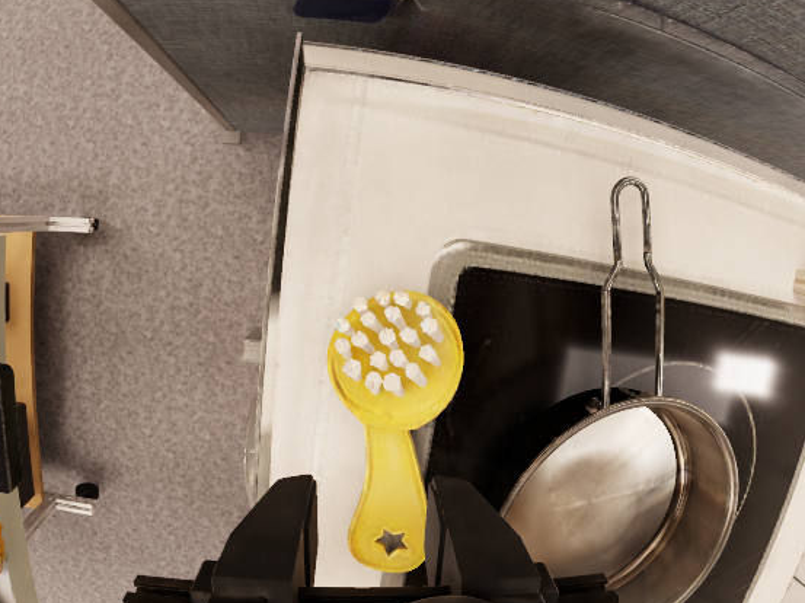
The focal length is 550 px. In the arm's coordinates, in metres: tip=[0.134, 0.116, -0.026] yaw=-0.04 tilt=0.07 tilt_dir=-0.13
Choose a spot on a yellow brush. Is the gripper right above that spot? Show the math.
Yellow brush: pixel (389, 382)
Going straight down, the gripper lands at: (359, 455)
Error right in the image: about 0.007 m
Error up in the image: about 0.033 m
Image right, in the arm's axes = (cos(yaw), sin(yaw)) = (cos(-0.04), sin(-0.04)) = (0.999, -0.040)
Image up, in the arm's axes = (-sin(yaw), cos(yaw)) = (0.040, 0.999)
Move = error right * image right + error up * image up = 0.007 * (0.999, -0.040) + 0.033 * (0.040, 0.999) = (0.008, 0.033) m
New position = tip + move = (0.134, 0.116) + (0.008, 0.033) = (0.142, 0.149) m
Length of the move = sqrt(0.008^2 + 0.033^2) = 0.034 m
Lined up (within 0.02 m)? 0.034 >= 0.02, so no
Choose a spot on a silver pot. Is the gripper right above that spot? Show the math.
Silver pot: pixel (638, 472)
Going straight down, the gripper lands at: (359, 455)
Error right in the image: about 0.105 m
Error up in the image: about -0.012 m
Image right, in the arm's axes = (cos(yaw), sin(yaw)) = (cos(-0.04), sin(-0.04)) = (0.999, -0.040)
Image up, in the arm's axes = (-sin(yaw), cos(yaw)) = (0.040, 0.999)
Move = error right * image right + error up * image up = 0.105 * (0.999, -0.040) + (-0.012) * (0.040, 0.999) = (0.104, -0.016) m
New position = tip + move = (0.134, 0.116) + (0.104, -0.016) = (0.238, 0.100) m
Length of the move = sqrt(0.104^2 + (-0.016)^2) = 0.105 m
Lined up (within 0.02 m)? 0.105 >= 0.02, so no
